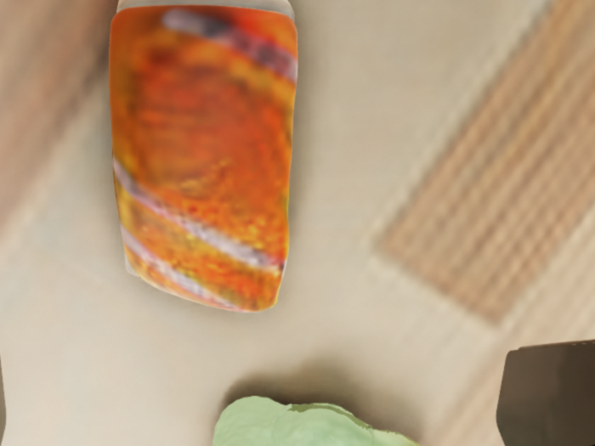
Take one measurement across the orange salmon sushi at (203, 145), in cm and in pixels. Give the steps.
Physical size ≈ 2.9 cm
Endpoints: (112, 145), (292, 145)
Apparent size = 292 − 112 = 180 px
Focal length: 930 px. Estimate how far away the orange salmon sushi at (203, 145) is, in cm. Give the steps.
Distance from the camera = focal length × physical size ÷ apparent size = 930 × 2.9 ÷ 180 = 15.0 cm
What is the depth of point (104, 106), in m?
0.173
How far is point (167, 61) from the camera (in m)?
0.144
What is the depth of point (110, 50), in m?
0.149
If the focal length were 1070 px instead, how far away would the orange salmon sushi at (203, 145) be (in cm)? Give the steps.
Distance from the camera = focal length × physical size ÷ apparent size = 1070 × 2.9 ÷ 180 = 17.2 cm
